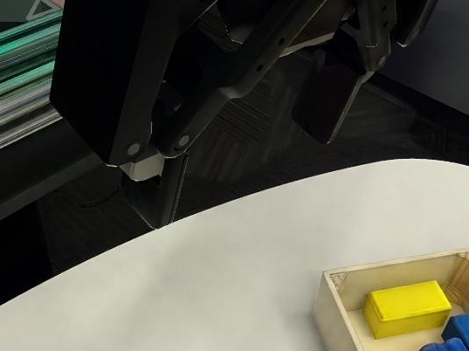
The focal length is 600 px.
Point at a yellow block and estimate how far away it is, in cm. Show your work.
Pixel: (382, 311)
Edge pixels: (364, 317), (448, 301)
Apparent size = √((448 − 364)² + (317 − 301)²) = 86 px
Real size ≈ 6.8 cm
Depth = focal length × real size / apparent size = 600 × 6.8 / 86 = 47.4 cm
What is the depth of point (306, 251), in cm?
56.1
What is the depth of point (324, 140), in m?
0.253
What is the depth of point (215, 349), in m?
0.483
